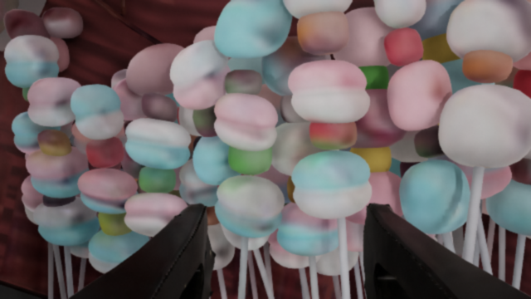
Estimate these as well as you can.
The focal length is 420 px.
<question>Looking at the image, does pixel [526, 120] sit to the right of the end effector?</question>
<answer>Yes</answer>
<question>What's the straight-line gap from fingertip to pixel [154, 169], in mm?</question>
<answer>115 mm</answer>
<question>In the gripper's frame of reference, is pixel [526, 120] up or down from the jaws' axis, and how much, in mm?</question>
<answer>9 mm up</answer>
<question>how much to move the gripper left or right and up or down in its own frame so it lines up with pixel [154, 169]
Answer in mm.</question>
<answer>58 mm left; 43 mm down</answer>
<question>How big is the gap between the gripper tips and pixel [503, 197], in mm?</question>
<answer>120 mm</answer>
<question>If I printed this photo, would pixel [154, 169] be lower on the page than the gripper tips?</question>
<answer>No</answer>
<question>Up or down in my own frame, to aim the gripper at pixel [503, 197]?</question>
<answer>Down</answer>
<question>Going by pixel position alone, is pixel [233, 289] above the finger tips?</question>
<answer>No</answer>
